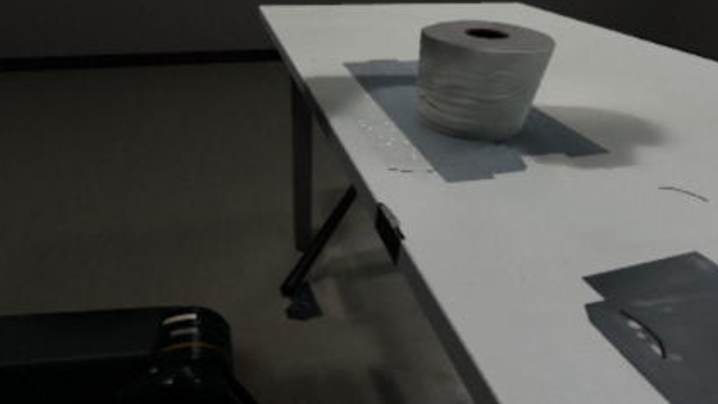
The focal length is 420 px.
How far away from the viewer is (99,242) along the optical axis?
1.34 m

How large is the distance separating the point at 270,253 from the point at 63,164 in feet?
3.54

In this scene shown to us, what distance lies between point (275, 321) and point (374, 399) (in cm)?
33.2

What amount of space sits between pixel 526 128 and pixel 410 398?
0.75m

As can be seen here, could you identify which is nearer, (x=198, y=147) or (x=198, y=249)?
(x=198, y=249)

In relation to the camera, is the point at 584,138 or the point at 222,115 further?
the point at 222,115

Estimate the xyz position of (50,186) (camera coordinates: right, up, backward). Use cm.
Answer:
(-121.8, 6.1, -157.2)

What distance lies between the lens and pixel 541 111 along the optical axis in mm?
545

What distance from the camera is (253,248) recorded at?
138.0 cm

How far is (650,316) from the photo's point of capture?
27.6 centimetres

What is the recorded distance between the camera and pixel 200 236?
140.7 cm

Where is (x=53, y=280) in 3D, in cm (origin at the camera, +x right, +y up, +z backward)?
(-90.7, -23.2, -119.5)

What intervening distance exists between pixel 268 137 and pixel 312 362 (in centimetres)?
126.4

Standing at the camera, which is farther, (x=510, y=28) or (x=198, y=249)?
(x=198, y=249)

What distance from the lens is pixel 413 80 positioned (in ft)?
2.02

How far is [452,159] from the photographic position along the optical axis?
426 mm

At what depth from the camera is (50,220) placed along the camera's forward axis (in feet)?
4.62
